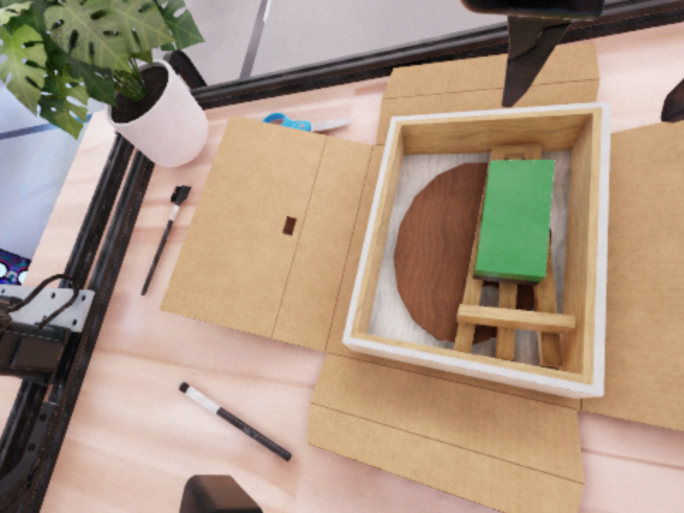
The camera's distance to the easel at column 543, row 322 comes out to 21.0 cm.
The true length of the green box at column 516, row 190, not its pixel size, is 9.7 cm.
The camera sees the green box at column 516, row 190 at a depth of 24.3 cm.
